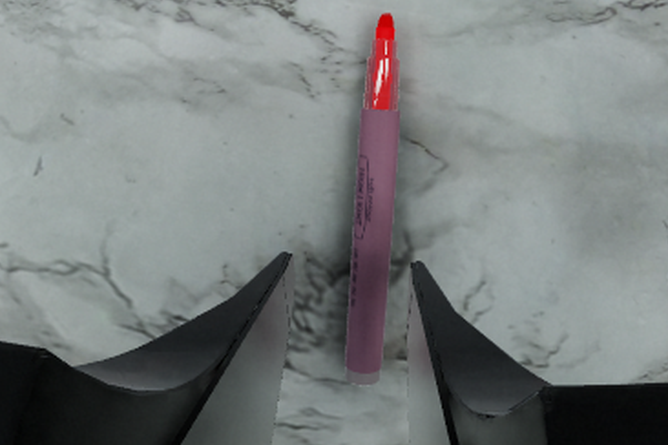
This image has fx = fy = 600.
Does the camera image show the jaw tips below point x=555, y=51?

Yes.

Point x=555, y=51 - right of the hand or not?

Yes

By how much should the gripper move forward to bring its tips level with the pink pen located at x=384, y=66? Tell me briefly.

Around 4.2 cm to go.

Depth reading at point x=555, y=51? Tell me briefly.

Roughly 16.1 cm from the viewpoint.

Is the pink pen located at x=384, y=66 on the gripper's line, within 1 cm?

No

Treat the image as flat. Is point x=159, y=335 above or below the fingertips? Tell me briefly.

In the image, point x=159, y=335 is below the fingertips.

